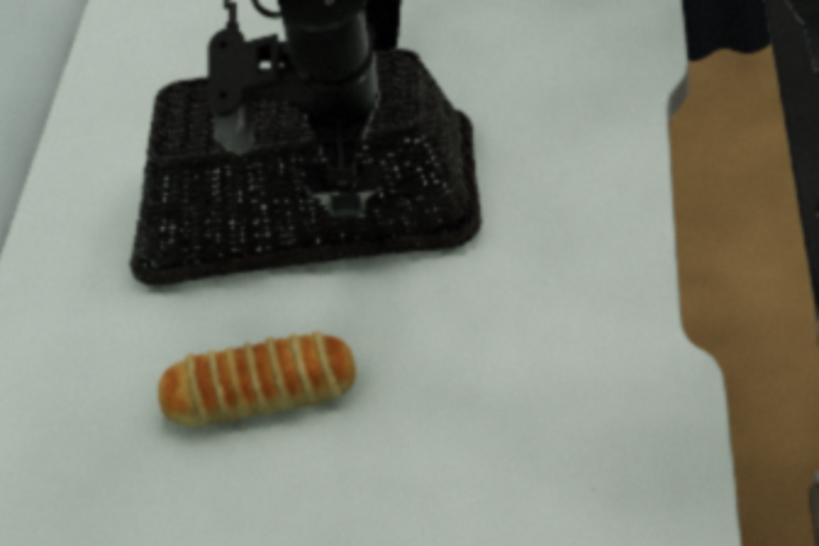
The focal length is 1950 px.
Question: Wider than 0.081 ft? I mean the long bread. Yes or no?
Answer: yes

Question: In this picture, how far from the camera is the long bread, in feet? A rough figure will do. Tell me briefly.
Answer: Seen from the camera, the long bread lies at a depth of 5 ft.

